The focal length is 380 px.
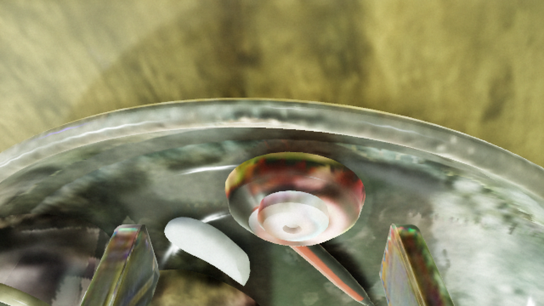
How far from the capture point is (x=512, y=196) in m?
0.119

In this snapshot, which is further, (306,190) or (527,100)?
(527,100)

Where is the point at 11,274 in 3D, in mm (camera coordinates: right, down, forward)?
(-88, 41, 127)

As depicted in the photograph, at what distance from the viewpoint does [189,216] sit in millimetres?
157

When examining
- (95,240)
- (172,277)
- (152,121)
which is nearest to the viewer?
(152,121)

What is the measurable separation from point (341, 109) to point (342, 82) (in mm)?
54

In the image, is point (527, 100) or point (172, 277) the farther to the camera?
point (172, 277)

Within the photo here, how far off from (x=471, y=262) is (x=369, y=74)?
0.100 metres

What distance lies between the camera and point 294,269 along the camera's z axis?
0.187m

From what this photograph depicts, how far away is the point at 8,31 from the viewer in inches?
4.86

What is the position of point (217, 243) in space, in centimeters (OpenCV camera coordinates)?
(-2.3, 3.8, 16.0)

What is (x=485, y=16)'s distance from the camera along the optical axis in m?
0.117

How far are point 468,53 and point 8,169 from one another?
142 millimetres

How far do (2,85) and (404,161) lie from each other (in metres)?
0.143

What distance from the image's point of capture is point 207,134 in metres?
0.118

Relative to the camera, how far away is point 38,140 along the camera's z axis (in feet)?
0.308

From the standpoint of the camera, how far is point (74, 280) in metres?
0.143
